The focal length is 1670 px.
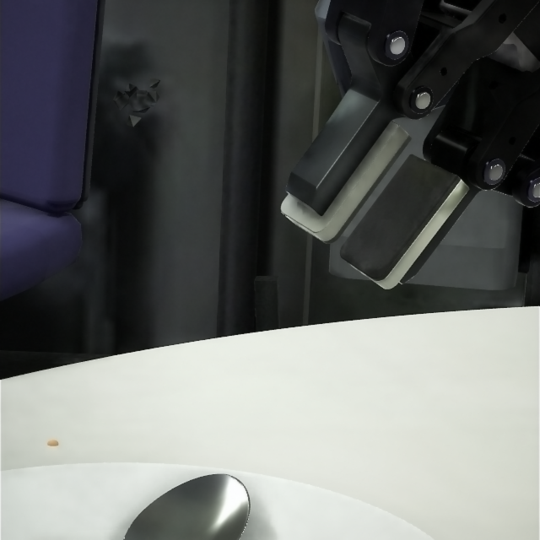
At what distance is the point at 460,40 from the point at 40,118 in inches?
50.73

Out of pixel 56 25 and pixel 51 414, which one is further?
pixel 56 25

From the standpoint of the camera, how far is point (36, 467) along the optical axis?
0.532 metres

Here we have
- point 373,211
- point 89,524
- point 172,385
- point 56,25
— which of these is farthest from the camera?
point 56,25

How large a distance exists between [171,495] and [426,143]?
134 millimetres

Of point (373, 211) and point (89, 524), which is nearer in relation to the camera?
point (373, 211)

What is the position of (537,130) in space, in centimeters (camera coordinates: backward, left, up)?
(-49.5, -7.9, 4.1)

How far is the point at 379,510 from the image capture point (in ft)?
1.661

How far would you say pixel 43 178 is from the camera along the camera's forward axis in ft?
5.619

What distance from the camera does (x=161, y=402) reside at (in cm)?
66.7

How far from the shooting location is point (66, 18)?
1651mm

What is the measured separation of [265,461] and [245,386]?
0.092m

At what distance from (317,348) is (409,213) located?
0.950 feet

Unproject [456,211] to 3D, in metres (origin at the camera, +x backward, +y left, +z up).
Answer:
(-0.474, -0.053, 0.017)

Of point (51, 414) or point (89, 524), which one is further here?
point (51, 414)

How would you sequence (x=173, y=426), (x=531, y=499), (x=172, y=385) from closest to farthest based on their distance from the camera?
(x=531, y=499) < (x=173, y=426) < (x=172, y=385)

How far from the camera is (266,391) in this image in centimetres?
68.8

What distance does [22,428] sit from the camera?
630 mm

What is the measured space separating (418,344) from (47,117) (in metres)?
0.988

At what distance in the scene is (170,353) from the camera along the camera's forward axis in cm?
73.5

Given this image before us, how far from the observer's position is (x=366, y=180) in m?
0.448

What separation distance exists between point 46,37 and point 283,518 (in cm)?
122.0

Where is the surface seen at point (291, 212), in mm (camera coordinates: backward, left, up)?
(-458, -6, 16)
